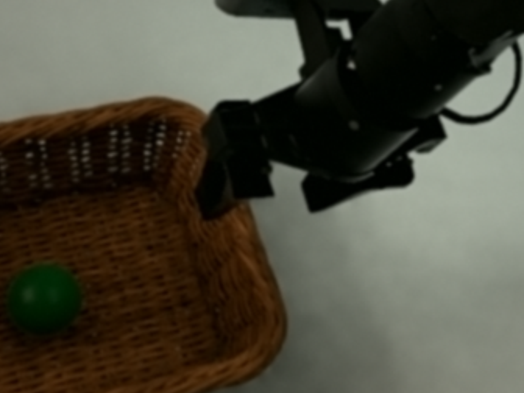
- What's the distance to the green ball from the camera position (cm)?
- About 69.2 centimeters
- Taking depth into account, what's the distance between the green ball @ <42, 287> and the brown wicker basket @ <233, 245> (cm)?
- About 11.6 centimeters
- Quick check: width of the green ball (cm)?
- About 4.2 centimeters
